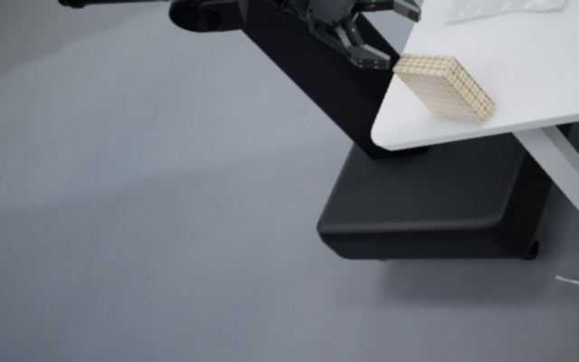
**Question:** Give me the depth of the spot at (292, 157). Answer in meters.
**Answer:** In this image, the depth of the spot at (292, 157) is roughly 3.12 m.

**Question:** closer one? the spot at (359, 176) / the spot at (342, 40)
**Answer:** Between the spot at (342, 40) and the spot at (359, 176), the nearer to the camera turns out to be the spot at (342, 40).

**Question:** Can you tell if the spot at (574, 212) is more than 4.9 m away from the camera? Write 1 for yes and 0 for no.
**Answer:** 0

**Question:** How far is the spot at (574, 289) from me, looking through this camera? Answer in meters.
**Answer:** From the lens, the spot at (574, 289) is about 2.07 m away.

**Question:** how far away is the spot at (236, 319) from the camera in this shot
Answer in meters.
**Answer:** The z-distance from the camera to the spot at (236, 319) is 2.81 m.

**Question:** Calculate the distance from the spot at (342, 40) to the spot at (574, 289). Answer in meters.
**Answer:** As the crow flies, the spot at (342, 40) to the spot at (574, 289) is 1.04 m.

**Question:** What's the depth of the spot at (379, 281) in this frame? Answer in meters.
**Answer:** The spot at (379, 281) lies at roughly 2.50 m from the camera.

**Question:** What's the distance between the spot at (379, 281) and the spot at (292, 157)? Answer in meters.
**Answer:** From the spot at (379, 281) to the spot at (292, 157) it is 0.74 m.

